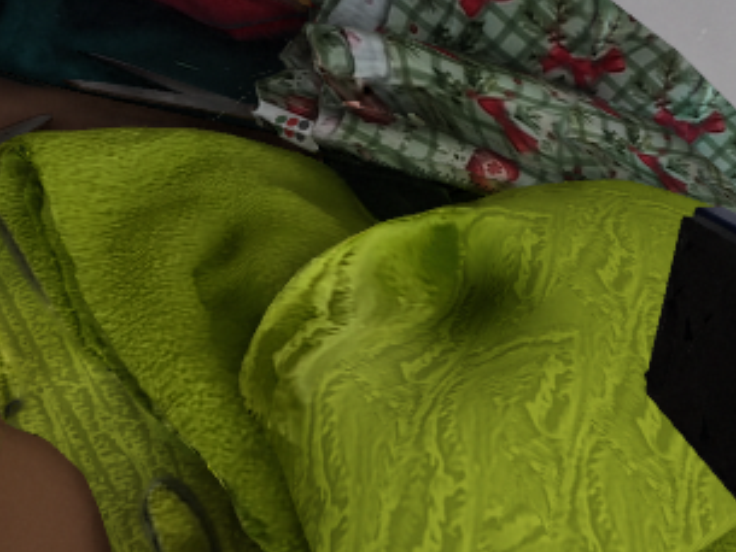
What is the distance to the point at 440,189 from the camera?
1.189ft

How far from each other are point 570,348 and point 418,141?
13.2 centimetres

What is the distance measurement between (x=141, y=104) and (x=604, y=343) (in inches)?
9.95

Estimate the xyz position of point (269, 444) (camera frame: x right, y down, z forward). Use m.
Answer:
(-0.031, 0.053, 0.220)

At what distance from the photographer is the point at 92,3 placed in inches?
14.87

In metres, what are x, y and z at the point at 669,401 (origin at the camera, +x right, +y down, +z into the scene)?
(0.038, 0.016, 0.091)

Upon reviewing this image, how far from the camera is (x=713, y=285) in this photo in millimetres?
83

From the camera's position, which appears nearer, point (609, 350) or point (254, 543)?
point (254, 543)

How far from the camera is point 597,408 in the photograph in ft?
0.781

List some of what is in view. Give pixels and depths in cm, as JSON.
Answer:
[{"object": "scissors", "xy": [182, 95], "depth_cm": 35.6}]

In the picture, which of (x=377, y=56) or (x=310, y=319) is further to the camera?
(x=377, y=56)

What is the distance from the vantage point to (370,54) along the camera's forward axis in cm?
31.0

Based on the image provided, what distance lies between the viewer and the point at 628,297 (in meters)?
0.278

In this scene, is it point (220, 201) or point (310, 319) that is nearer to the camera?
point (310, 319)

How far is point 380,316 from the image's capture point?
250 mm

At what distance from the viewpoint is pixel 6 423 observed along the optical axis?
0.220m

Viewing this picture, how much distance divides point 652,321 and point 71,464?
0.701 ft

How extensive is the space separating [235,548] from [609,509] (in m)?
0.116
